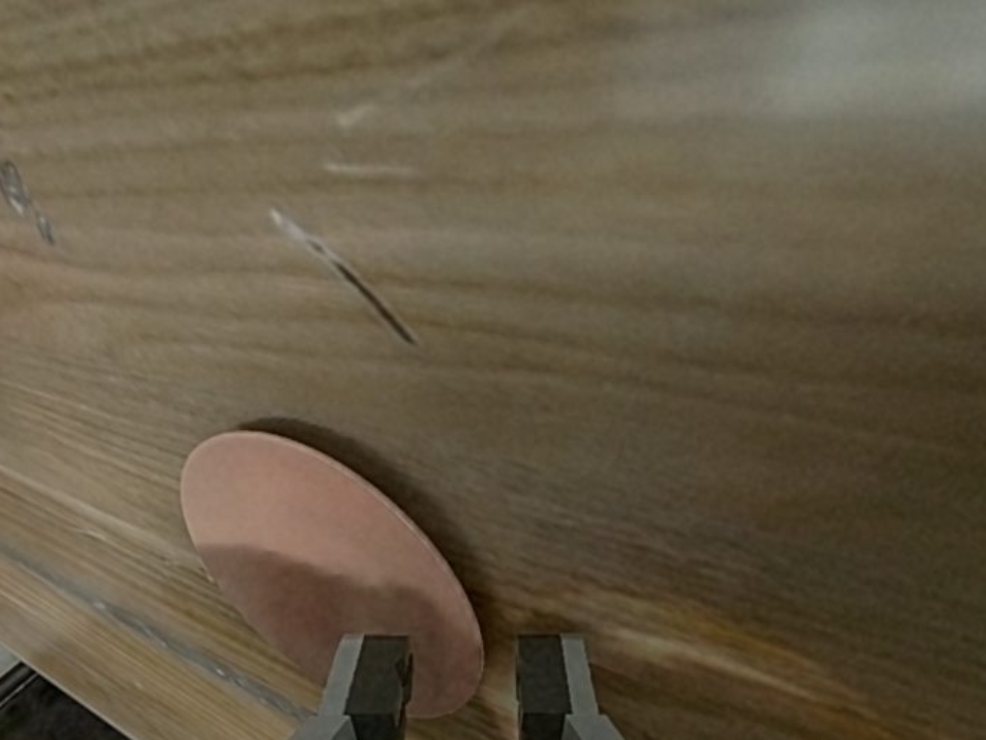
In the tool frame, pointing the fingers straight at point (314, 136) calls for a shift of 2.4 cm to the left and 10.5 cm up.
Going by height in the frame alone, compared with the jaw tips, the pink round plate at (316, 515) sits higher.
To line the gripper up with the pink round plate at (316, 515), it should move 4.0 cm to the left and 1.8 cm up.
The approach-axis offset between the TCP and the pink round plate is 2.4 cm.
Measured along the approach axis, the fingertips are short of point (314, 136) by 2.3 cm.
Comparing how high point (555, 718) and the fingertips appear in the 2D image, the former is lower.
